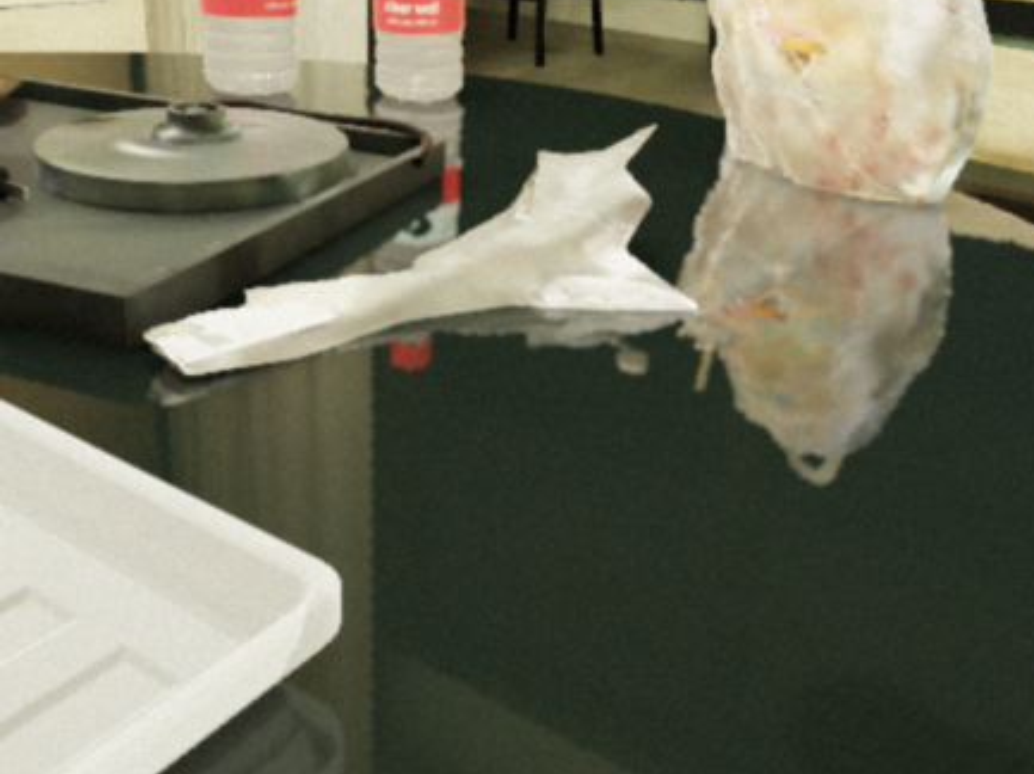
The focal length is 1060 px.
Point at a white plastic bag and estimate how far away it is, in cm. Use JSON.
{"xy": [875, 53], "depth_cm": 54.1}
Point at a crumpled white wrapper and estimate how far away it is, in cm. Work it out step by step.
Location: (559, 230)
Endpoints: (146, 337), (637, 225)
Apparent span = √((637 - 146)² + (337 - 225)²) = 504 px
Physical span ≈ 19.1 cm
Distance from the camera = focal length · physical span / apparent span = 1060 · 19.1 / 504 = 40.2 cm
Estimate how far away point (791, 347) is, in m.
0.39
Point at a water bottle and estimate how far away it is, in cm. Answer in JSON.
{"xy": [254, 44], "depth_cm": 68.8}
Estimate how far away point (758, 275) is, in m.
0.46
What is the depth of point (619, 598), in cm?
24.6
